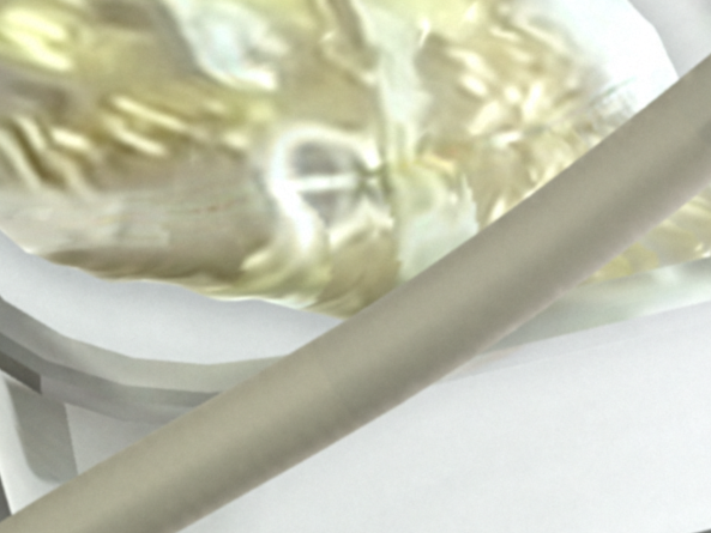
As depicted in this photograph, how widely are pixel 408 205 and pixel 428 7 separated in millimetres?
31

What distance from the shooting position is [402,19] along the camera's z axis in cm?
33.8

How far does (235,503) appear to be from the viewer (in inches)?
10.99

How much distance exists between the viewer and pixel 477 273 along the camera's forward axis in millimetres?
234

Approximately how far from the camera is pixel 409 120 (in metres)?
0.328

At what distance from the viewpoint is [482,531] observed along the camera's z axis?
0.301 m

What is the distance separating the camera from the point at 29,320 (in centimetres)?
26.1

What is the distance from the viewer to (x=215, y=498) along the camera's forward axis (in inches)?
9.41

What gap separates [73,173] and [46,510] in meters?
0.090

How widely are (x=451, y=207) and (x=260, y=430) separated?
0.087m

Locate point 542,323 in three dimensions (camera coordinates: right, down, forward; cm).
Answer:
(1.7, 0.5, 26.3)

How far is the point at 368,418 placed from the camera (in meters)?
0.238

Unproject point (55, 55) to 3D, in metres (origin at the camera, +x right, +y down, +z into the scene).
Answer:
(-0.034, -0.024, 0.336)

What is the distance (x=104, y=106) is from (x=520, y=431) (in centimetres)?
7.2

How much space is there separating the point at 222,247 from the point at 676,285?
0.067 metres

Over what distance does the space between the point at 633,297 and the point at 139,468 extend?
2.03 inches

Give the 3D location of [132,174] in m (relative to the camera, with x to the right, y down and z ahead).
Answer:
(-0.024, -0.010, 0.324)

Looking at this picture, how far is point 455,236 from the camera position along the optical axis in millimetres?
319
